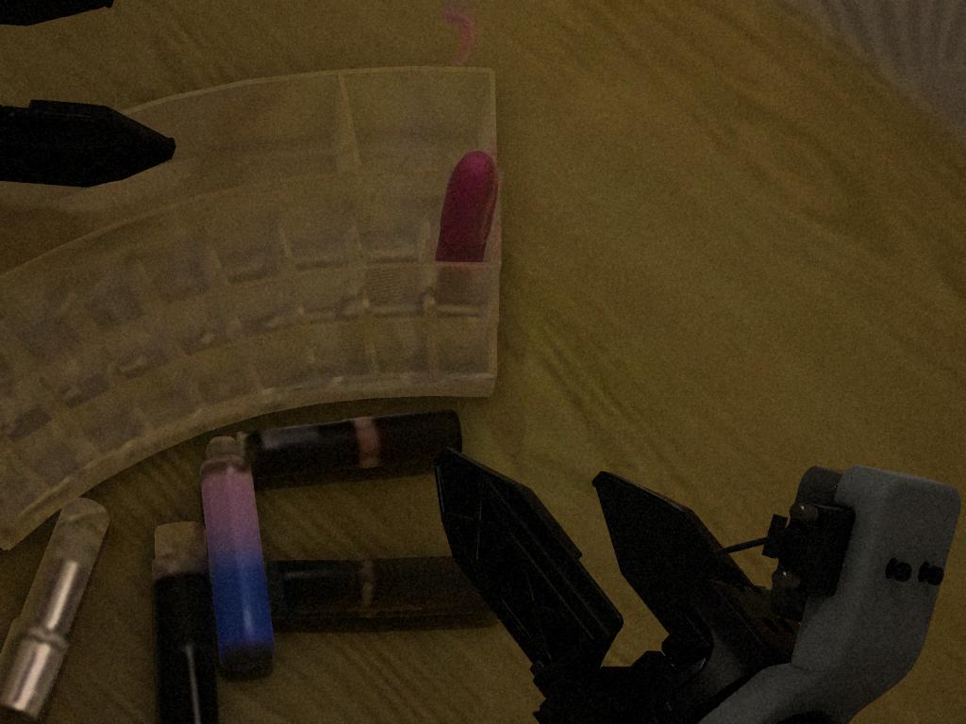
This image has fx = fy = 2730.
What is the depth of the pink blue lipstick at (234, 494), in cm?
99.8
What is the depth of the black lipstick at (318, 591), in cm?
94.1
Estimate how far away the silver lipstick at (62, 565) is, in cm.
92.8
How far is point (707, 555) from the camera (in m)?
0.819
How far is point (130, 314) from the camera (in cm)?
101.6
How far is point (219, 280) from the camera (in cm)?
100.4
